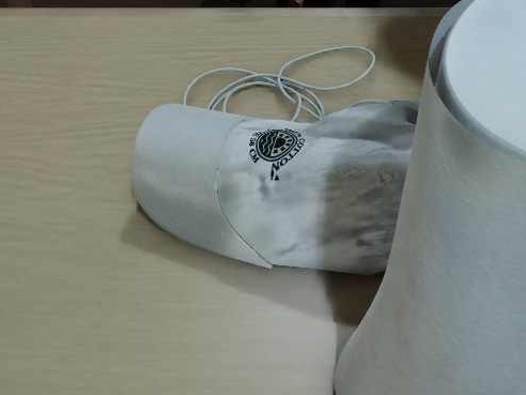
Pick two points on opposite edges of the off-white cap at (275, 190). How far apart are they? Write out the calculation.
Physical span ≈ 11.8 cm
Edge pixels: (275, 120), (275, 264)
Apparent span = 264 − 120 = 144 px
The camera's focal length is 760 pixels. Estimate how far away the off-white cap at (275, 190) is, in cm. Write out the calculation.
Depth = focal length × physical span / apparent span = 760 × 11.8 / 144 = 62.3 cm
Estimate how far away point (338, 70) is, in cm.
76.4
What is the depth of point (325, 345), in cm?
54.4
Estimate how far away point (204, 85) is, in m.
0.759
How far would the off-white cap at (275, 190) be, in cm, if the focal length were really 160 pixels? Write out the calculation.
Depth = focal length × physical span / apparent span = 160 × 11.8 / 144 = 13.1 cm
